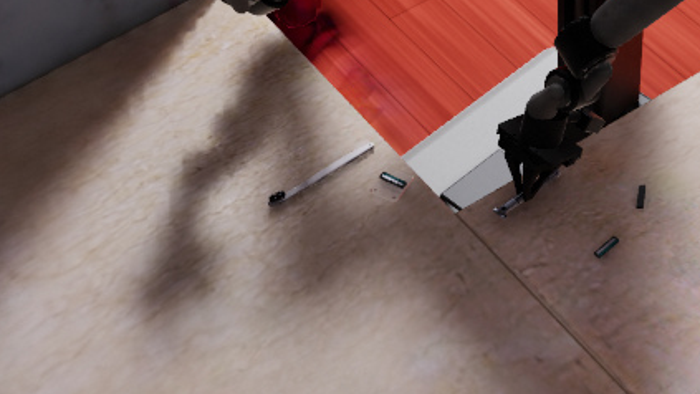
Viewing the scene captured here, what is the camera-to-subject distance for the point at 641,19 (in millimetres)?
1756

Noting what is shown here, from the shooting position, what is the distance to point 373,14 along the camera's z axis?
10.540ft

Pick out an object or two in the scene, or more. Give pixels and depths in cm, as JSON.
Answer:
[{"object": "white toothbrush", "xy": [341, 164], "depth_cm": 209.0}, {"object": "clear cartridge packet", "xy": [393, 182], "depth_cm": 205.6}]

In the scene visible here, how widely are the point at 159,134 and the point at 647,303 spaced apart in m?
0.761

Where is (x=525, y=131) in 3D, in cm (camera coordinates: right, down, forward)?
(22.9, -8.5, 191.8)

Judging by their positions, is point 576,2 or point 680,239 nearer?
point 680,239

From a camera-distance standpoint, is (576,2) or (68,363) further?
(576,2)

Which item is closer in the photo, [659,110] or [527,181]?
[527,181]

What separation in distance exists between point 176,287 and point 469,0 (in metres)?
1.426

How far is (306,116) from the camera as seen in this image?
85.42 inches

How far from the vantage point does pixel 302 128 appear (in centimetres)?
215.5

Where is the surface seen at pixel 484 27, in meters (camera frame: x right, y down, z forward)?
(0.287, -0.363, 3.148)

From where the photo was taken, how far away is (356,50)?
3.143 metres

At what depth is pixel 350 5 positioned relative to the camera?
3238 millimetres

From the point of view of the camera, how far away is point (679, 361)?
1.823 m

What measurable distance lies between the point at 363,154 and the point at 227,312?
0.319 metres

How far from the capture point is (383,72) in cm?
309.2

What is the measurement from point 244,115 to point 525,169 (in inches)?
18.54
